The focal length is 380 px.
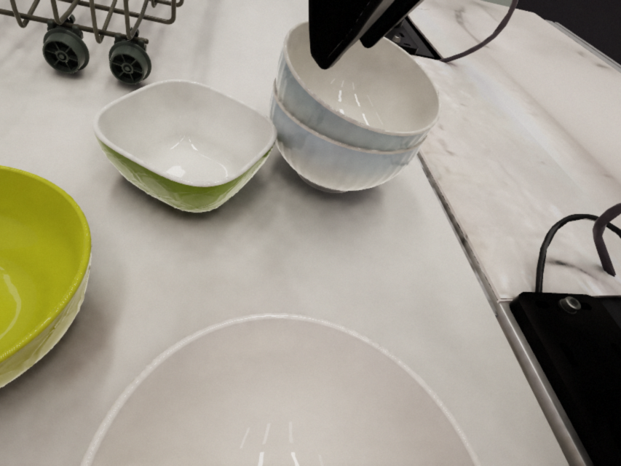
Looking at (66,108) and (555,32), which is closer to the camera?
(66,108)

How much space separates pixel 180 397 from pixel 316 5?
6.66 inches

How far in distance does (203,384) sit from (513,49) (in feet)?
2.591

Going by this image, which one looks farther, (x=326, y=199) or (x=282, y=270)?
(x=326, y=199)

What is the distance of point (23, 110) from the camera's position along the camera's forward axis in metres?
0.277

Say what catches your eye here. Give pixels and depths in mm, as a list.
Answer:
- grey dish rack (131,65): 317 mm
- white square bowl (192,120): 287 mm

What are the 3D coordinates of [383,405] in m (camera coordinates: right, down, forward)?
(0.027, 0.065, 0.144)

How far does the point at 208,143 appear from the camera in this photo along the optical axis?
0.291 m

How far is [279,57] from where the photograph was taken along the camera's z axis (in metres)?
0.246

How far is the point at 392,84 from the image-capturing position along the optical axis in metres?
0.310

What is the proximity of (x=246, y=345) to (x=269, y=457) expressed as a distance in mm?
46

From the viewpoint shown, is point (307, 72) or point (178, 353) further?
point (307, 72)

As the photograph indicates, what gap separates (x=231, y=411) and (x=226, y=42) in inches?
16.82

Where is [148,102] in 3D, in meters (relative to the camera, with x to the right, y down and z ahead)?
(-0.115, -0.093, 0.261)

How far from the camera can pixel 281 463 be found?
146 mm

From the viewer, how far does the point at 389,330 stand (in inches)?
9.19

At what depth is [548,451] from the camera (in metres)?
0.209

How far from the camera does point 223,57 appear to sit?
1.370 ft
